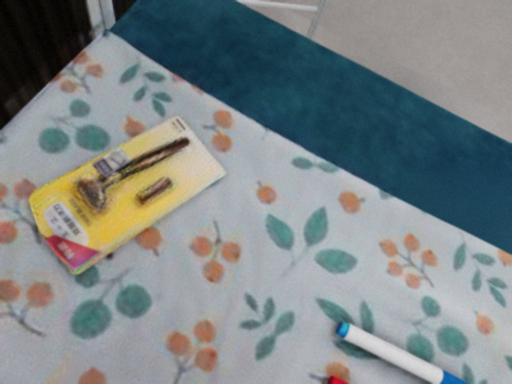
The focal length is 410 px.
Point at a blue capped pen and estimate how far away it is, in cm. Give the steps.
Position in the image: (406, 357)
Opposite edges: (337, 326), (441, 378)
Apparent size = √((441 - 337)² + (378 - 326)²) = 116 px
Real size ≈ 11.1 cm
Depth = focal length × real size / apparent size = 410 × 11.1 / 116 = 39.2 cm
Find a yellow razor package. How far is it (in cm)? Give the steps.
Position in the image: (174, 175)
Opposite edges: (45, 240), (198, 136)
Apparent size = √((198 - 45)² + (240 - 136)²) = 185 px
Real size ≈ 18.8 cm
Depth = focal length × real size / apparent size = 410 × 18.8 / 185 = 41.7 cm
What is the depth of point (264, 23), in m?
0.573
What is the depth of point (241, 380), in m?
0.376
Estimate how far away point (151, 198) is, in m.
0.422
